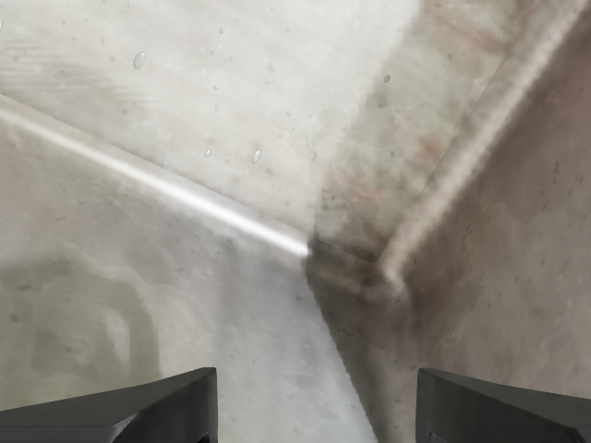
[request] Distance between pixel column 500, row 420 and pixel column 379, row 24 please
[cm] Roughly is fine. Tell me briefly.
[reply] ~27 cm
[request] Now find how far pixel column 186, row 407 is from pixel column 70, row 332. [cm] Roughly is fine. Tell me briefly.
[reply] Roughly 15 cm.
[request] Depth reading at pixel column 164, row 416? [cm] Roughly is fine. Answer in a sentence.
[reply] The depth is 10 cm.
[request] What's the straight distance from pixel column 483, row 427 over to pixel column 164, row 416? [cm] Roughly is fine. Tell me briefly.
[reply] Close to 4 cm.
[request] Is it the case that pixel column 70, row 332 is closer to the camera than pixel column 500, row 420? Return a boolean.
[reply] False
